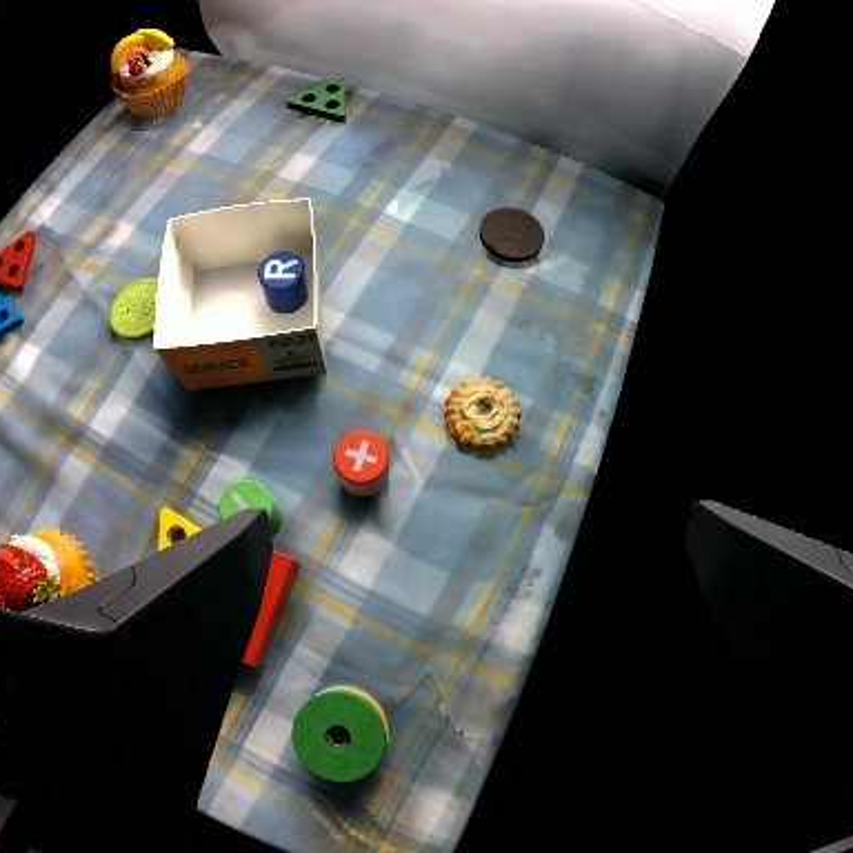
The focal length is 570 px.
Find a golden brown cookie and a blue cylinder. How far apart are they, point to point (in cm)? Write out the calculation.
Golden brown cookie: at (476, 412), depth ≈ 31.7 cm
Blue cylinder: at (274, 269), depth ≈ 31.0 cm
Gap in the image plane ≈ 14.3 cm
Depth gap = 31.7 − 31.0 = 0.7 cm
Distance = √(gap in the image plane² + depth gap²) = √(14.3² + 0.7²) = 14.3 cm
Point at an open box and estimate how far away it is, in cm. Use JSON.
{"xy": [229, 252], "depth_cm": 32.9}
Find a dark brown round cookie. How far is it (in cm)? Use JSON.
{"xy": [516, 243], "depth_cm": 36.3}
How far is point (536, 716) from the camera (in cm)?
91.6
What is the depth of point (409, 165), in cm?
38.7
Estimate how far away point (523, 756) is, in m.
0.920
